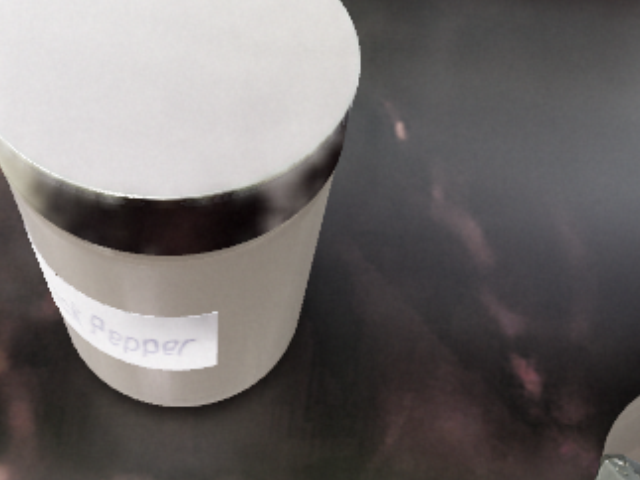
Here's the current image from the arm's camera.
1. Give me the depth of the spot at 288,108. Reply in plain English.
The depth at the spot at 288,108 is 136 mm.
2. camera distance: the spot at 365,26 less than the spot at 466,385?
No.
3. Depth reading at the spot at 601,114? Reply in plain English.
Along the camera's viewing axis, the spot at 601,114 is 310 mm out.
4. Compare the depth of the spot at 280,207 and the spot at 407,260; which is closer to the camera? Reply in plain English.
Of the spot at 280,207 and the spot at 407,260, the shallower in depth is the spot at 280,207.
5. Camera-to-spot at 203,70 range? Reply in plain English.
As far as I can tell, the spot at 203,70 is 138 mm from the camera.
